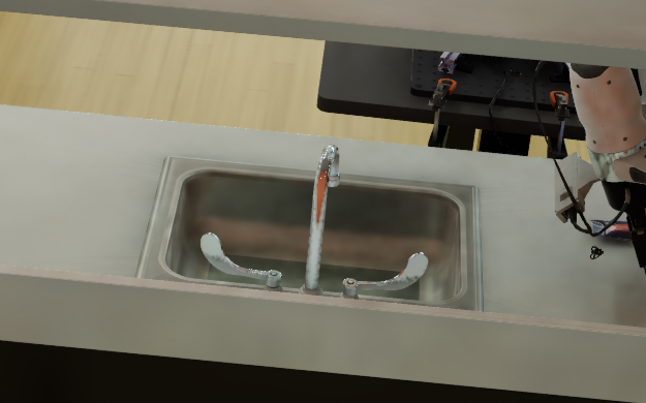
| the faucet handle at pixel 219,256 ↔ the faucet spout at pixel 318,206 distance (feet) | 0.6 |
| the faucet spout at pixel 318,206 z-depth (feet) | 8.1 |
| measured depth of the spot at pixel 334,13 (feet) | 7.3 |
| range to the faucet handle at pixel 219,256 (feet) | 8.3 |
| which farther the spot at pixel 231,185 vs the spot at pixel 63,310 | spot at pixel 231,185 |
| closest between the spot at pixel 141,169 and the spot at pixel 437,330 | spot at pixel 437,330 |
